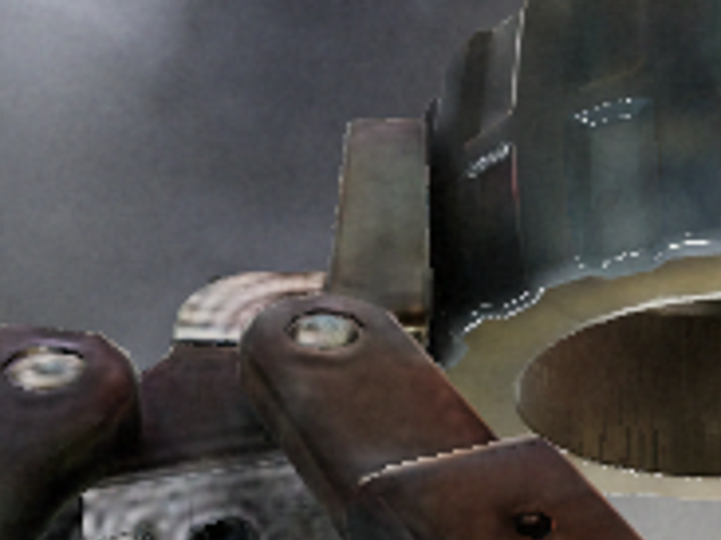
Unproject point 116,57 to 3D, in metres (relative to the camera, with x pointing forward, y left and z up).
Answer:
(0.254, 0.035, 0.031)

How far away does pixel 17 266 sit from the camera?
310mm

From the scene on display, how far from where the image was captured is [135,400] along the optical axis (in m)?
0.116

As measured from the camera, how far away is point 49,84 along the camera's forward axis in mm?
261

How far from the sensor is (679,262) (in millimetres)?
137

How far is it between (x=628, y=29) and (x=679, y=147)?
14 mm

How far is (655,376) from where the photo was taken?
0.592 ft

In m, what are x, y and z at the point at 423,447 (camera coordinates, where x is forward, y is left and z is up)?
(0.108, -0.004, -0.011)

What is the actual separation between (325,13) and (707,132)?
0.113 metres

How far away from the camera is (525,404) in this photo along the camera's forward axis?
16.6 cm

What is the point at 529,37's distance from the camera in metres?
0.151

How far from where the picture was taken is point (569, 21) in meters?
0.149

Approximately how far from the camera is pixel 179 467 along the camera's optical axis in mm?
116

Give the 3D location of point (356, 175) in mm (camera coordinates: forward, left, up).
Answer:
(149, 0, 8)
